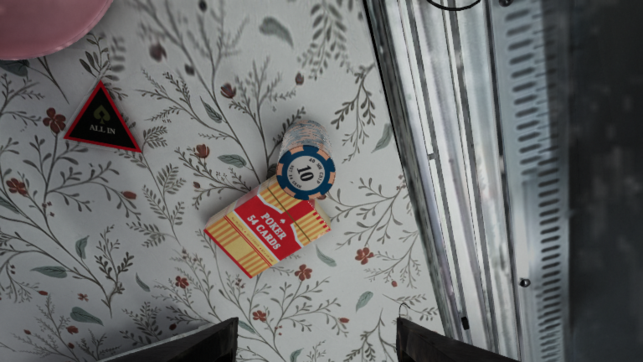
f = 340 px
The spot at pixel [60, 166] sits 29 cm from the camera.
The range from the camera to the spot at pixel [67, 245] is 32 cm.
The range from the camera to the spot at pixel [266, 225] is 29 cm.
